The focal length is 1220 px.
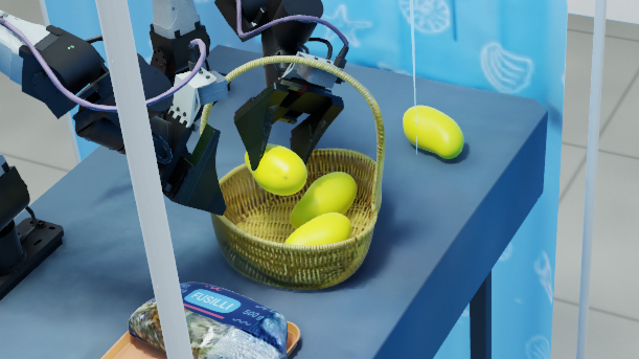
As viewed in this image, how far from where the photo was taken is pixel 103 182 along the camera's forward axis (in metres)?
1.872

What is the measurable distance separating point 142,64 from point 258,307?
347 millimetres

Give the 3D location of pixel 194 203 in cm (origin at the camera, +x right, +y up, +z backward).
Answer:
(-15.2, -2.9, -147.6)

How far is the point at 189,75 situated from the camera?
1349mm

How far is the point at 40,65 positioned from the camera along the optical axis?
1.390 m

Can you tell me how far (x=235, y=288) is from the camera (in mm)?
1637

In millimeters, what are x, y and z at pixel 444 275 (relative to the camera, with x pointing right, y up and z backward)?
(173, -133, -1686)

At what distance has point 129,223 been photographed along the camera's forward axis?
177.9cm

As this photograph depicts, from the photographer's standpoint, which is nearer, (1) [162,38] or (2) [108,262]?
(2) [108,262]

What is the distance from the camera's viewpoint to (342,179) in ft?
5.659

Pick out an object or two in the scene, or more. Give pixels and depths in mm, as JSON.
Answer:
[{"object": "yellow mango", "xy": [444, 141], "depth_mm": 1820}]

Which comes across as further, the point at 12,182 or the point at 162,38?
the point at 162,38

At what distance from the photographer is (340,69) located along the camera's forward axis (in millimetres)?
1605

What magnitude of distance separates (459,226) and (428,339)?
0.163 meters

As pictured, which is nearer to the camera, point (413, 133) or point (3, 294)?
point (3, 294)

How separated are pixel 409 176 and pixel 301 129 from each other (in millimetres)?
216

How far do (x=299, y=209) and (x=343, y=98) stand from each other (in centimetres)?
37.7

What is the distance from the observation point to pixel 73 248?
1.739m
